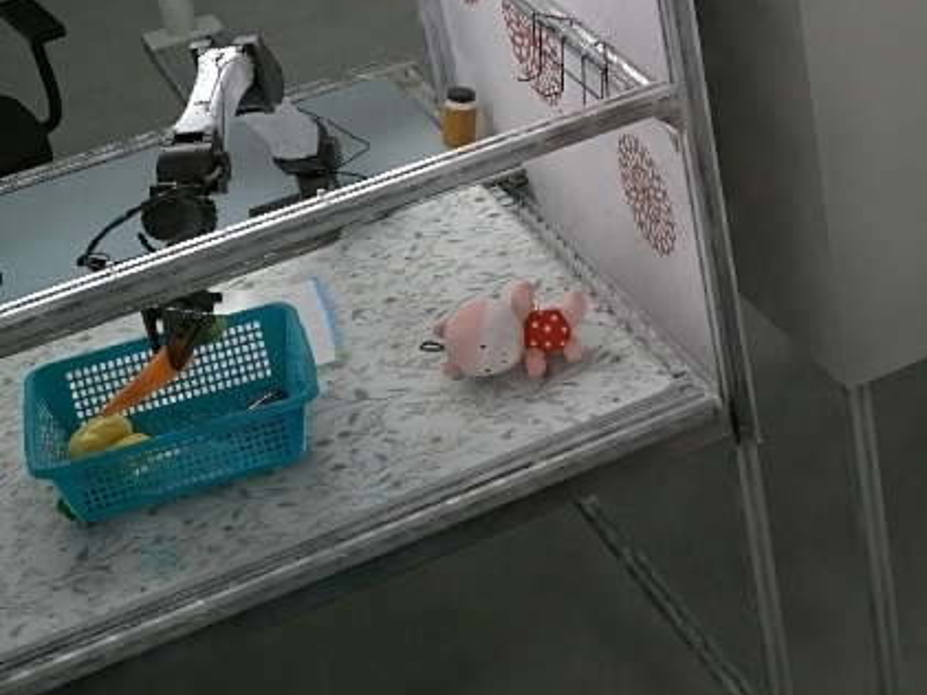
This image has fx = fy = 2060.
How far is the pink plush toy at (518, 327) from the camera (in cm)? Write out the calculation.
Real size ≈ 18.3 cm
Opposite edges: (434, 326), (573, 329)
Size in the image = √((573 − 434)² + (329 − 326)²) = 139 px
Depth = focal length × real size ÷ size in the image = 2060 × 18.3 ÷ 139 = 271.2 cm
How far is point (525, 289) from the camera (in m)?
2.705
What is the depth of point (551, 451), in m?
2.544
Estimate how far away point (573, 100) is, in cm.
292.5
